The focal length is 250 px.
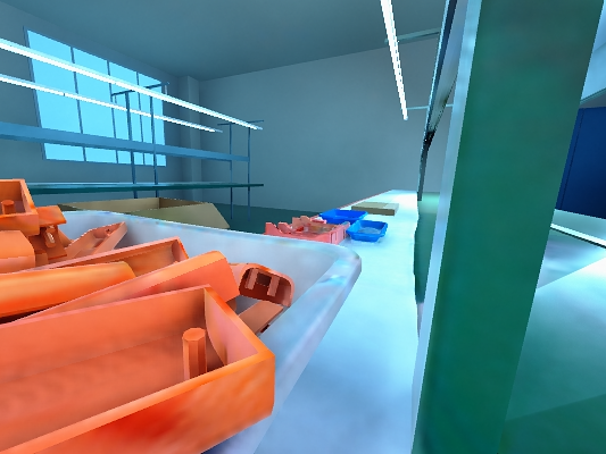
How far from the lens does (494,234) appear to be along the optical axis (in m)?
0.104

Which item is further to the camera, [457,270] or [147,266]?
[147,266]

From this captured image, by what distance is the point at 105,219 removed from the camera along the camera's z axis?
0.966ft

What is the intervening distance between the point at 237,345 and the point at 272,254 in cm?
16.0

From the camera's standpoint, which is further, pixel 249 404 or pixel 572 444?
pixel 572 444

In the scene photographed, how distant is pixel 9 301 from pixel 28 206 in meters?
0.101

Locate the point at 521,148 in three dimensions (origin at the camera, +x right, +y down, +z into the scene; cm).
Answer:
(7.7, -2.8, 9.7)

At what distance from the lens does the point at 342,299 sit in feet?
0.387

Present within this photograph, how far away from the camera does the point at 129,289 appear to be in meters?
0.070

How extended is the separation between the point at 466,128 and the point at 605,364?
0.275 metres

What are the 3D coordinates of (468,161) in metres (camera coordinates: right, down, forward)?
(0.063, -0.025, 0.103)

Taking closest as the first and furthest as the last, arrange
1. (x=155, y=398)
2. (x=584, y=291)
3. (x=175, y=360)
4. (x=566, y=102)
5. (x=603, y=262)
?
(x=155, y=398) → (x=175, y=360) → (x=566, y=102) → (x=584, y=291) → (x=603, y=262)

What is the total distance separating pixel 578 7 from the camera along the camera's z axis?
0.087m

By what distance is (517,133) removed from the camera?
97mm

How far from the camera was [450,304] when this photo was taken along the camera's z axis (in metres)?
0.114

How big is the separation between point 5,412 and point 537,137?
0.160 meters

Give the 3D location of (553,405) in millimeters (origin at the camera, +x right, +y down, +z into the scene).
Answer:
(166, 121, 185)

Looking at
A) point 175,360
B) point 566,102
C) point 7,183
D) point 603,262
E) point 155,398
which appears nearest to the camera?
point 155,398

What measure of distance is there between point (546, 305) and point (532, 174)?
342mm

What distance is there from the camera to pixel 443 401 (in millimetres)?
122

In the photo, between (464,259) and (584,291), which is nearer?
(464,259)

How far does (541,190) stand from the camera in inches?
3.82
